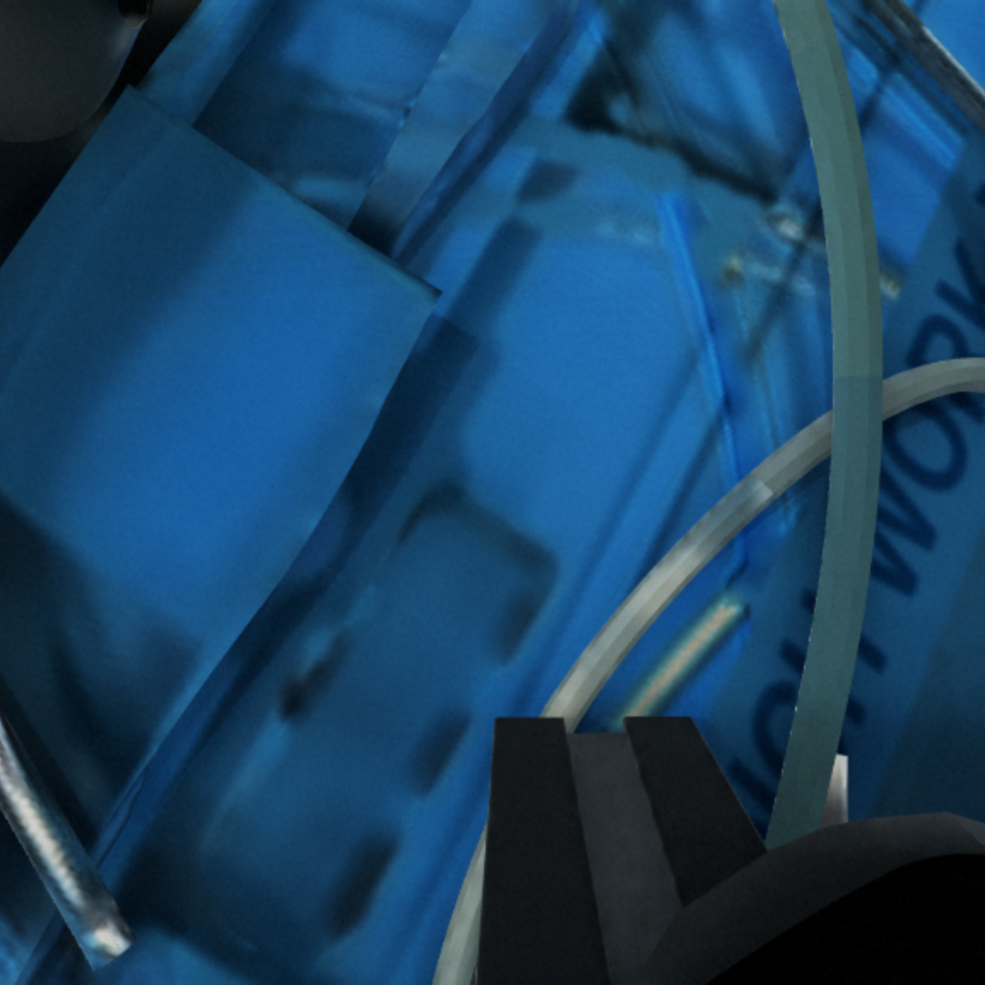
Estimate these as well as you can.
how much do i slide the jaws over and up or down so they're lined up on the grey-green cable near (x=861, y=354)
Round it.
3 centimeters to the right / 5 centimeters up
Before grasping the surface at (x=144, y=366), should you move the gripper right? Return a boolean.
False
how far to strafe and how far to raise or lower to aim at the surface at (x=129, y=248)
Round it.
5 centimeters to the left / 6 centimeters up
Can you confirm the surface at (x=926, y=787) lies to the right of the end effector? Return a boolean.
True
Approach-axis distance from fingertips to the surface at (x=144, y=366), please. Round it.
2 centimeters
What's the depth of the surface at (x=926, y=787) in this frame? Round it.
9 centimeters
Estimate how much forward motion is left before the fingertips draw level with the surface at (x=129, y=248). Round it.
3 centimeters
